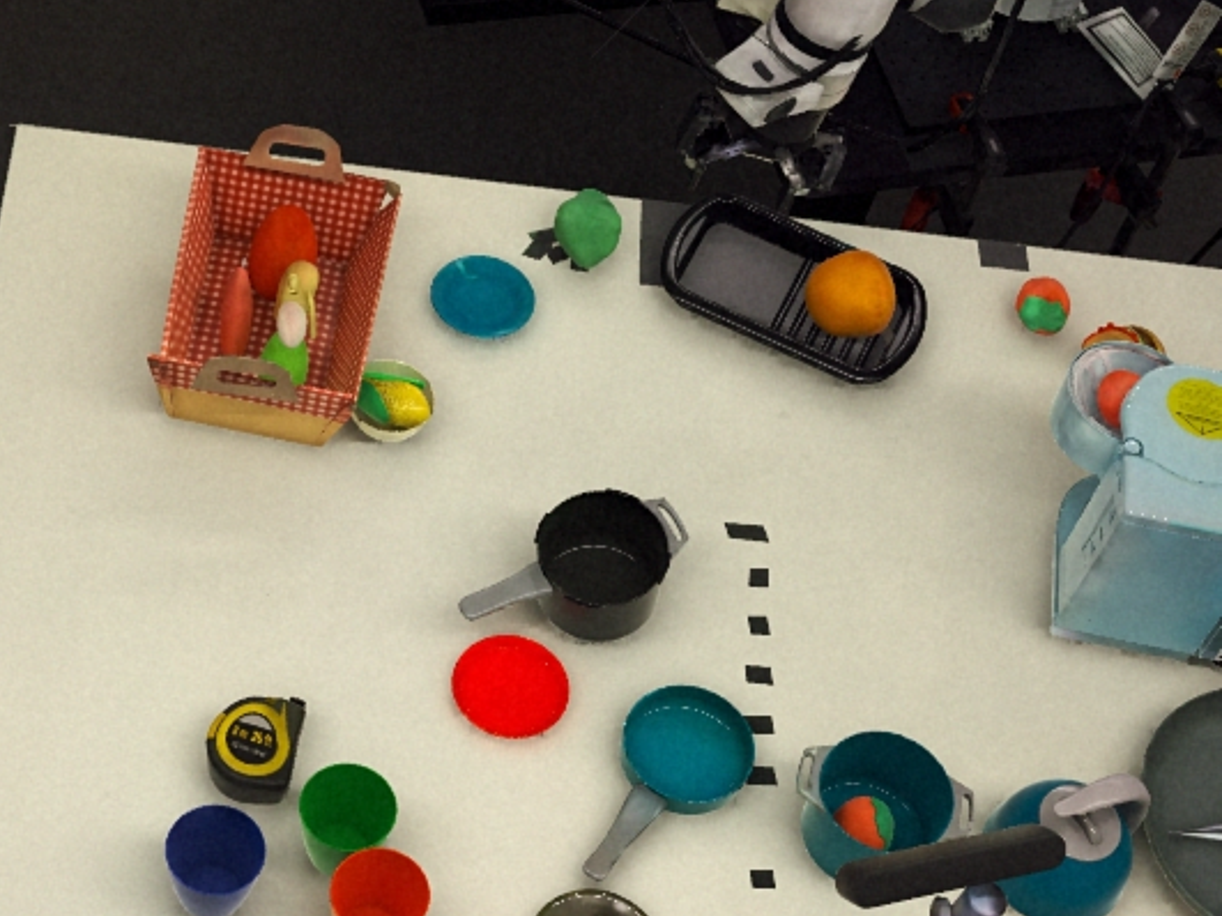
The tape measure at <240, 769> lies at roughly 2.0 m from the camera.
